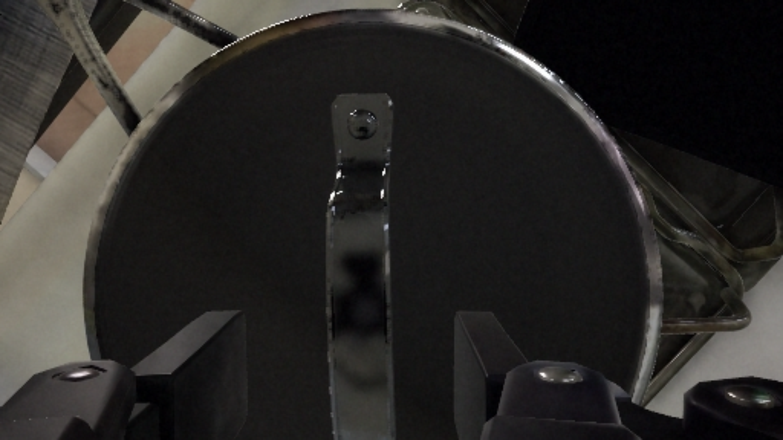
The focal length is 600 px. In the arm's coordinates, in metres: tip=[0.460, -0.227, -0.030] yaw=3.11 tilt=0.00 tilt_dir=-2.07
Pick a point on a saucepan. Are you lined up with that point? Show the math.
Saucepan: at (123, 112)
Spot straight below the gripper: (354, 335)
Error right in the picture ≈ -0.073 m
Error up in the picture ≈ 0.055 m
Picture right, in the arm's axes = (cos(yaw), sin(yaw)) = (cos(3.11), sin(3.11)) = (-1.000, 0.032)
Picture up, in the arm's axes = (-sin(yaw), cos(yaw)) = (-0.032, -1.000)
Move = error right × picture right + error up × picture up = -0.073 × (-1.000, 0.032) + 0.055 × (-0.032, -1.000) = (0.071, -0.057) m
New position = tip + move = (0.460, -0.227) + (0.071, -0.057) = (0.531, -0.284) m
Length of the move = √(0.071² + (-0.057)²) = 0.091 m
Lined up (within 0.02 m)? 0.091 ≥ 0.02, so no
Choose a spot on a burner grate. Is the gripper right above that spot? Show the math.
Burner grate: at (714, 324)
Spot straight below the gripper: (354, 335)
Error right in the picture ≈ 0.152 m
Error up in the picture ≈ -0.029 m
Picture right, in the arm's axes = (cos(yaw), sin(yaw)) = (cos(3.11), sin(3.11)) = (-1.000, 0.032)
Picture up, in the arm's axes = (-sin(yaw), cos(yaw)) = (-0.032, -1.000)
Move = error right × picture right + error up × picture up = 0.152 × (-1.000, 0.032) + (-0.029) × (-0.032, -1.000) = (-0.151, 0.034) m
New position = tip + move = (0.460, -0.227) + (-0.151, 0.034) = (0.309, -0.193) m
Length of the move = √((-0.151)² + 0.034²) = 0.155 m
Lined up (within 0.02 m)? 0.155 ≥ 0.02, so no
